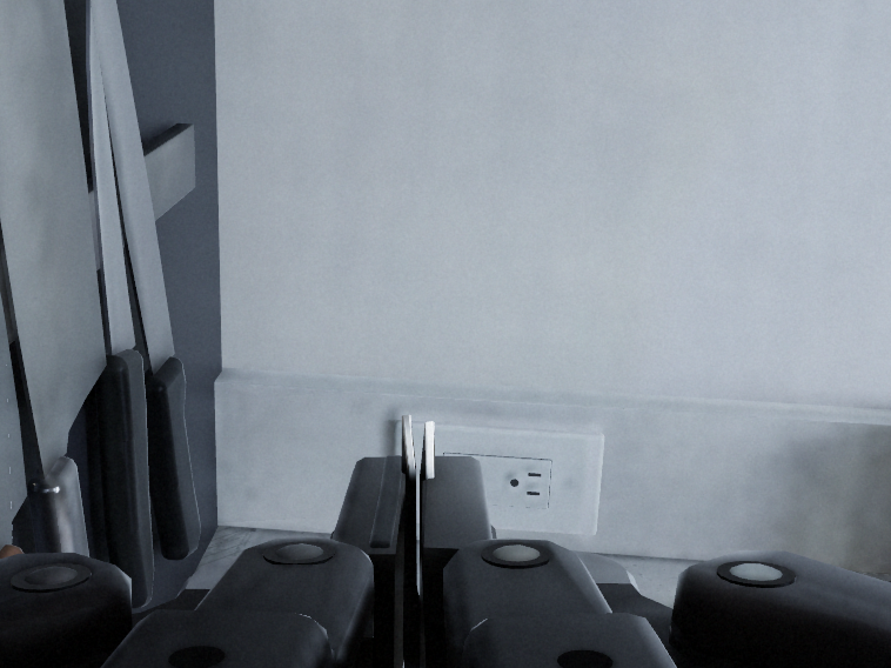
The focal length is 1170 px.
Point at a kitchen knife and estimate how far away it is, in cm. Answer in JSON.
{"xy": [124, 399], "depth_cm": 50.0}
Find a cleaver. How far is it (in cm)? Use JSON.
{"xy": [60, 328], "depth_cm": 43.7}
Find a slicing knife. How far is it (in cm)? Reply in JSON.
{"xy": [128, 169], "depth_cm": 50.6}
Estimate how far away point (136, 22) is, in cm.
54.3
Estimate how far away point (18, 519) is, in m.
0.444
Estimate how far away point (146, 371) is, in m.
0.570
